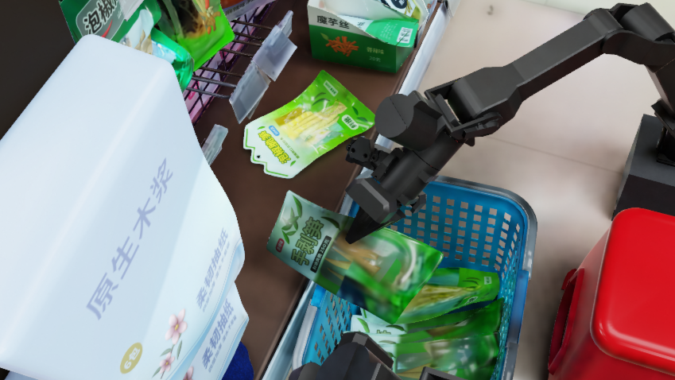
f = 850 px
Please, the length of the green snack packet at x=317, y=114? Tell me briefly.

Around 201 millimetres, longest side.

From where the camera stands, is the red stool or the white tissue pack at x=114, y=206 closer? Tell me briefly.

That's the white tissue pack.

